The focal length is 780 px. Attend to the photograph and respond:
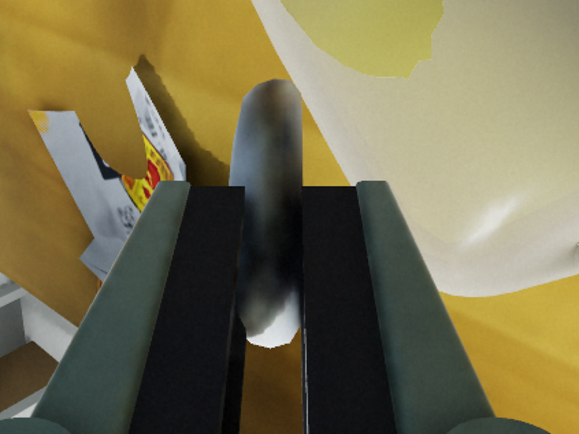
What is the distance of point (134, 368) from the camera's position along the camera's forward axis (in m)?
0.072

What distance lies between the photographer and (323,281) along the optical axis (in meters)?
0.086

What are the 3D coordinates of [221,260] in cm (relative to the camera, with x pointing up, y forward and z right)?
(-0.5, 9.0, -0.8)

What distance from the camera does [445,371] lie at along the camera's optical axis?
7.1 centimetres

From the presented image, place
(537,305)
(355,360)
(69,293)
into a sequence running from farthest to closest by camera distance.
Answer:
(69,293)
(537,305)
(355,360)

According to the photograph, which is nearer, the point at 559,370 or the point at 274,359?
the point at 559,370

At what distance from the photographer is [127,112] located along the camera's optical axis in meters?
0.405

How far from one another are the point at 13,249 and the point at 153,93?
23.5 cm

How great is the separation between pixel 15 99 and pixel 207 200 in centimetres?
41.3

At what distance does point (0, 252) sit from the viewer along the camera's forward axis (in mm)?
575

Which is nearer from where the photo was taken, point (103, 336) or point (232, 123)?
point (103, 336)

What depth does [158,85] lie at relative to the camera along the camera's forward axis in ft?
1.247

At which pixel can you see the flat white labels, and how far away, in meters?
[107, 212], 0.447 meters

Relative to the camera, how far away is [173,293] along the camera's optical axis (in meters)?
0.084

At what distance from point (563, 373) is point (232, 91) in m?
0.180

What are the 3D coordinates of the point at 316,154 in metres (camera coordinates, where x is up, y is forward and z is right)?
(0.026, 0.326, 0.011)

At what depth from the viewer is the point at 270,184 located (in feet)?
0.349

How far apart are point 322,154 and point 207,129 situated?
70mm
